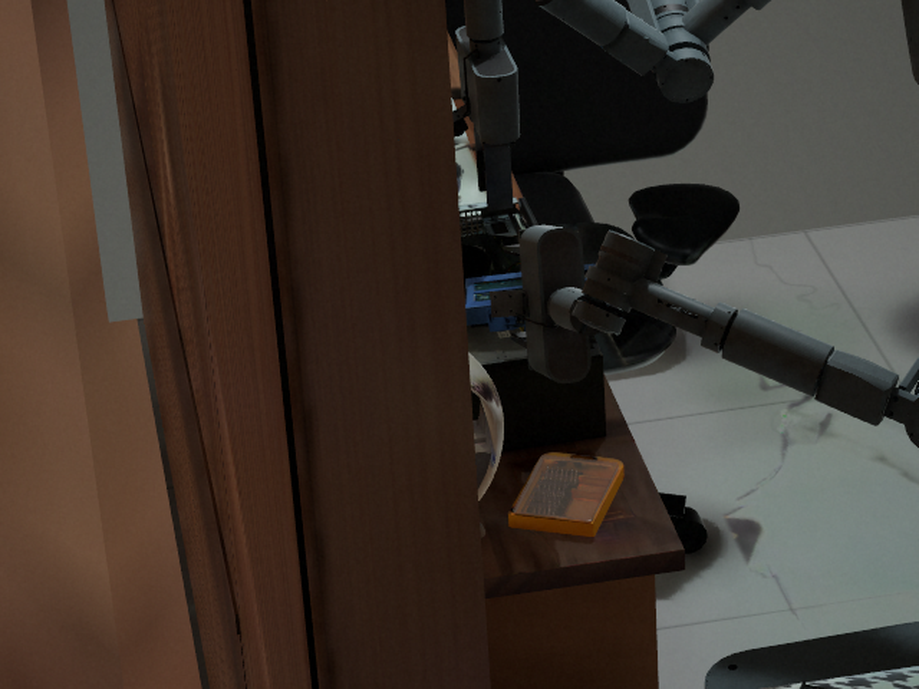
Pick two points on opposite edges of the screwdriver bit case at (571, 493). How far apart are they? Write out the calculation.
Real span ≈ 9.7 cm
Edge pixels: (521, 488), (612, 498)
Span in pixels = √((612 - 521)² + (498 - 488)²) = 92 px
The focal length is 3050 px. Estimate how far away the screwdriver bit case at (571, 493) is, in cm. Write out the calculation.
Distance = focal length × real span / span in pixels = 3050 × 9.7 / 92 = 321.6 cm
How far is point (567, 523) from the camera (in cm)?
316.0
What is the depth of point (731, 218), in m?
4.258
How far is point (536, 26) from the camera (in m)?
4.610
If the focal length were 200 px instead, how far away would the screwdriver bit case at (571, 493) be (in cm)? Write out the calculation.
Distance = focal length × real span / span in pixels = 200 × 9.7 / 92 = 21.1 cm
